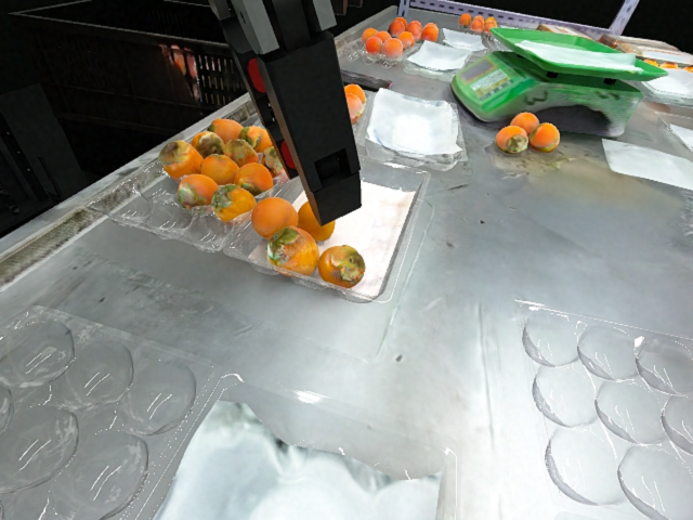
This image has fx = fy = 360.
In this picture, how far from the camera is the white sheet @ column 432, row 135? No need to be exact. 57 centimeters
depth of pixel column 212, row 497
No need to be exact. 19 centimeters
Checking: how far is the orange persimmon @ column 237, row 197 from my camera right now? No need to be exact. 35 centimeters
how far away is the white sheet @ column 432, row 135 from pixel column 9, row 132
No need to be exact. 82 centimeters
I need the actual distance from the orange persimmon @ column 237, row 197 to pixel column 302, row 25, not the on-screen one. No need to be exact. 19 centimeters
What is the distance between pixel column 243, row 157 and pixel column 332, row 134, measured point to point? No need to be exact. 23 centimeters
